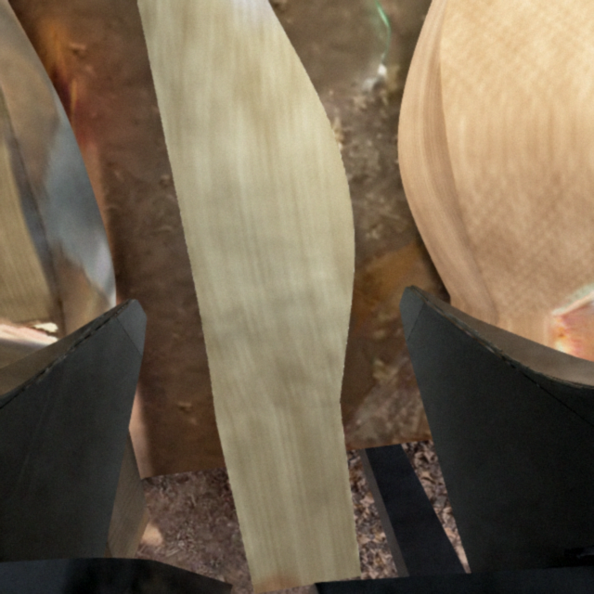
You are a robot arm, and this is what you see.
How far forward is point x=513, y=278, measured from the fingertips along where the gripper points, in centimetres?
1.7 cm
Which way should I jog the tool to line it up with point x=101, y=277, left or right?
left
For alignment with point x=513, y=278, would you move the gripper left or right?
right
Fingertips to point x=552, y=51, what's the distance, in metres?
0.121 m
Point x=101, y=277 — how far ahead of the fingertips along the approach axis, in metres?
0.043 m
